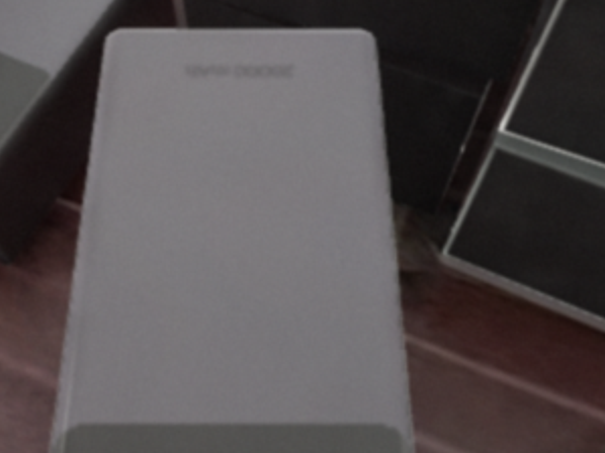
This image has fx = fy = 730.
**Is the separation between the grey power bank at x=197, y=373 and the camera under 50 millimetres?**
no

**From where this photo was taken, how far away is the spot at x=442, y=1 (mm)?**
191 millimetres

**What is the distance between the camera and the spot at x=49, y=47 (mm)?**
244 millimetres

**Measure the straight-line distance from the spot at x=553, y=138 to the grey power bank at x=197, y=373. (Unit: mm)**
130 millimetres

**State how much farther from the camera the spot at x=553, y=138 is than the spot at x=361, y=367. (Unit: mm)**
90 millimetres

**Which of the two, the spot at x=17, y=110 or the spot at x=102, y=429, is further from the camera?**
the spot at x=17, y=110

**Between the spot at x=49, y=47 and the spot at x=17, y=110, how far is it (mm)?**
27 millimetres

